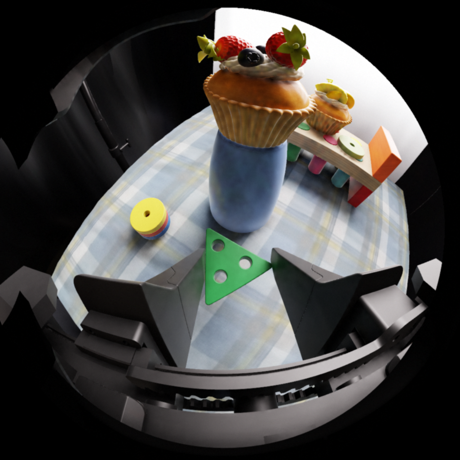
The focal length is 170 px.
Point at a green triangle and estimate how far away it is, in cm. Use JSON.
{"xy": [224, 263], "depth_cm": 11.0}
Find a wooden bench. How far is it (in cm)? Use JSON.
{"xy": [360, 173], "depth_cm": 16.7}
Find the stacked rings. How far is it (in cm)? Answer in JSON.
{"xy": [143, 209], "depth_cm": 17.2}
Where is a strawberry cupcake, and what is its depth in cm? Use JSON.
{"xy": [272, 88], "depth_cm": 6.0}
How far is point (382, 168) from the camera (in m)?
0.139
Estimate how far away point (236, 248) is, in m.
0.114
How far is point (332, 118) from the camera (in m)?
0.150
